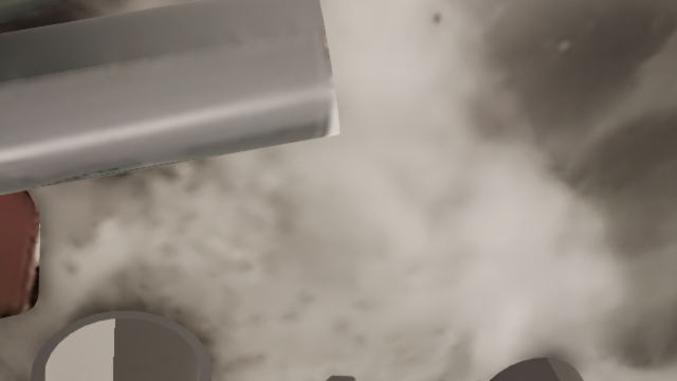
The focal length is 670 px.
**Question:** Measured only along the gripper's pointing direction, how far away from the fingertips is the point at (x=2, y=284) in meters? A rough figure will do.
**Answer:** 0.03 m

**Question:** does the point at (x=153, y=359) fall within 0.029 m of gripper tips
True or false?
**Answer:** false

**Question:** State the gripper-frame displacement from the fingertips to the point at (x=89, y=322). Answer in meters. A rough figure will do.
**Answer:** left 0.06 m, then up 0.00 m, then forward 0.03 m

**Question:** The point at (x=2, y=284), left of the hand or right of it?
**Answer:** left

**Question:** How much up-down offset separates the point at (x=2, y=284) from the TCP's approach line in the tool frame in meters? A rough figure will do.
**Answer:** up 0.01 m

